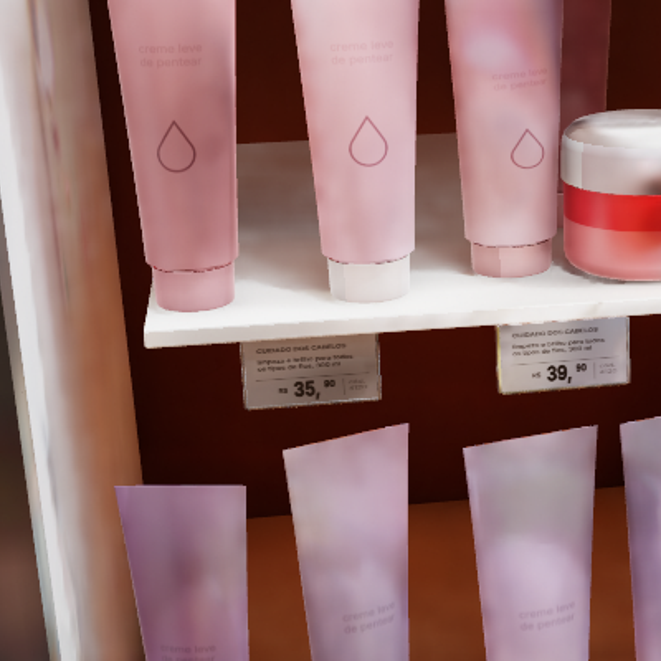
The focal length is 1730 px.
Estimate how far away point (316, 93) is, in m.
0.796
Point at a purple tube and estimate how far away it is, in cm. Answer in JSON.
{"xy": [182, 584], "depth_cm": 86.4}
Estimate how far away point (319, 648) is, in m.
0.879
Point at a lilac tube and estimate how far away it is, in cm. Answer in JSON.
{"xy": [506, 486], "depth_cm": 86.2}
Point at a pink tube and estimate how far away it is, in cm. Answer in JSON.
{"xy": [200, 119], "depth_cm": 79.0}
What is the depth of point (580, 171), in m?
0.841
